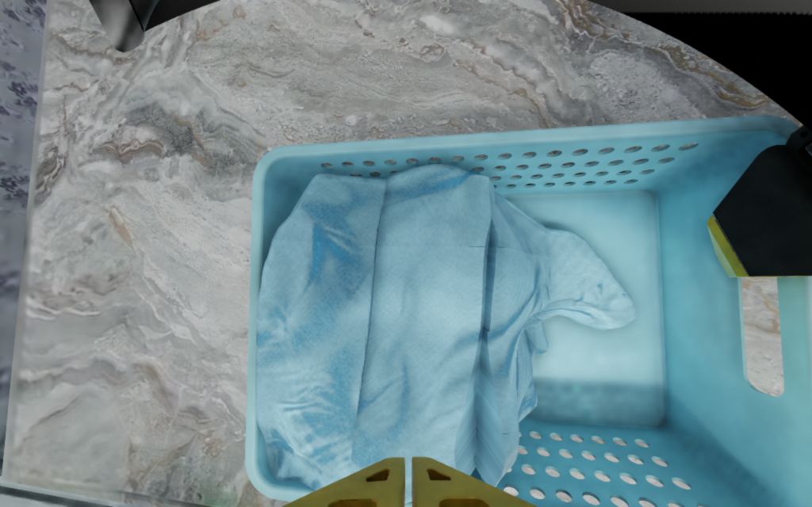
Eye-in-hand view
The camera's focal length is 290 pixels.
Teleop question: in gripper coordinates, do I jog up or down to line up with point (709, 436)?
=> down
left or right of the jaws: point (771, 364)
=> right
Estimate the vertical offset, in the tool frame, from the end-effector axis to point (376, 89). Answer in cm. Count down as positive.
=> -18.8
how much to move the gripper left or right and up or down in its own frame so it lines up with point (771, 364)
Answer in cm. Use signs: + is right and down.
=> [26.9, 3.5]
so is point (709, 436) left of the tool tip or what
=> Nope
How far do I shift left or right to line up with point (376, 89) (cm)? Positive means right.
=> -2.8
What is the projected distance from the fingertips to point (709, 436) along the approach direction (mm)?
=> 90
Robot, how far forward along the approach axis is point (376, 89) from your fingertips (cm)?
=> 20.8
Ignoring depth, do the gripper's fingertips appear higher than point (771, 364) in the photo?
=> Nope
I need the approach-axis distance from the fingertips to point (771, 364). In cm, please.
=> 12.5
